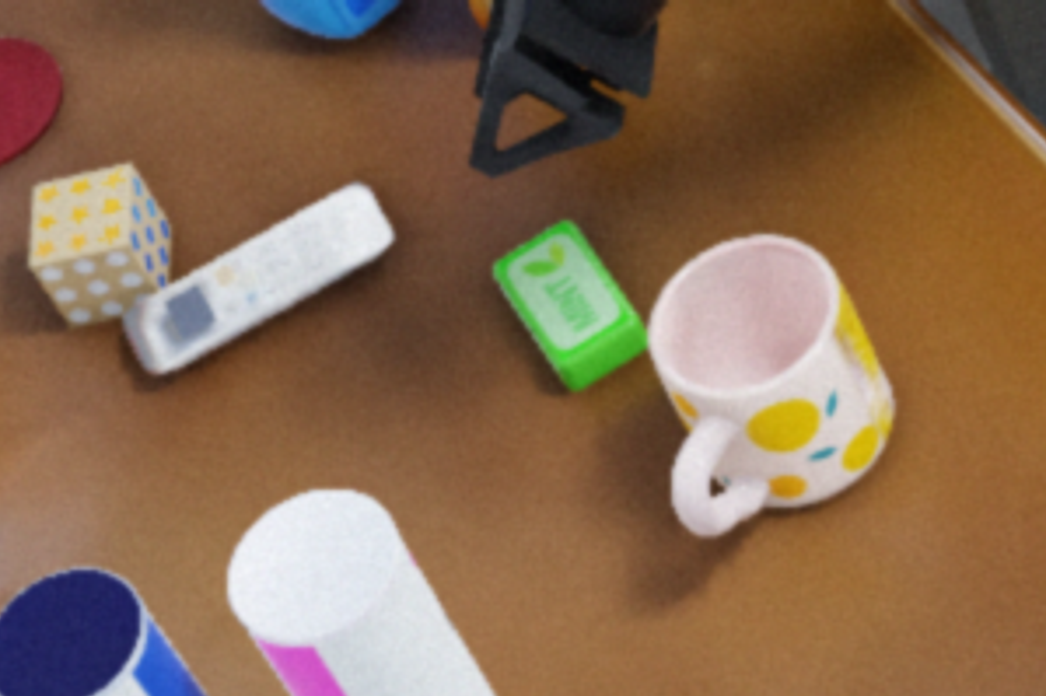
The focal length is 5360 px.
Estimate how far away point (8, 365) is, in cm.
275.3
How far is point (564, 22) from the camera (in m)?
2.412
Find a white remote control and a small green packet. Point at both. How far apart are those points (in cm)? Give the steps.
White remote control: at (204, 299), depth ≈ 271.1 cm
Small green packet: at (596, 341), depth ≈ 260.7 cm
Difference in the image plane ≈ 20.1 cm
Depth difference = 271.1 − 260.7 = 10.4 cm
Distance = √(difference in the image plane² + depth difference²) = √(20.1² + 10.4²) = 22.6 cm
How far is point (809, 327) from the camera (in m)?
2.563
